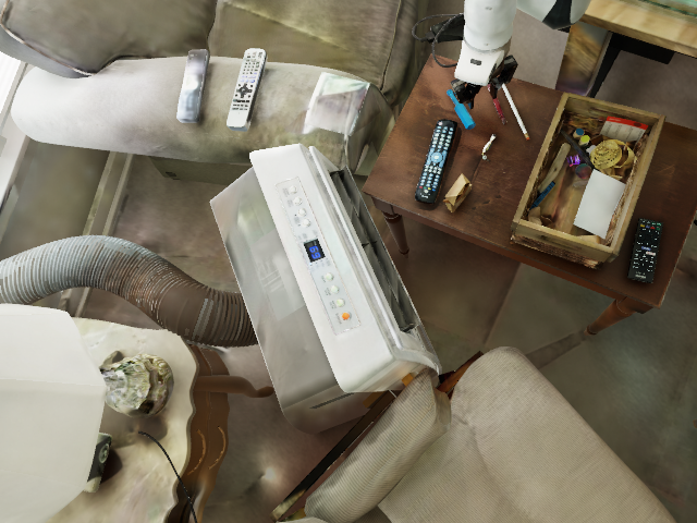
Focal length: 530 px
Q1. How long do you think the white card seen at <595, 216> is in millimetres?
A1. about 125 millimeters

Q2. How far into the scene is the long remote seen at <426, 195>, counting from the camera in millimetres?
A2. about 1175 millimeters

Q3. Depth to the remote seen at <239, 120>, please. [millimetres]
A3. about 1173 millimeters

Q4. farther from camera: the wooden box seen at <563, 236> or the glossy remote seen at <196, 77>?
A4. the glossy remote

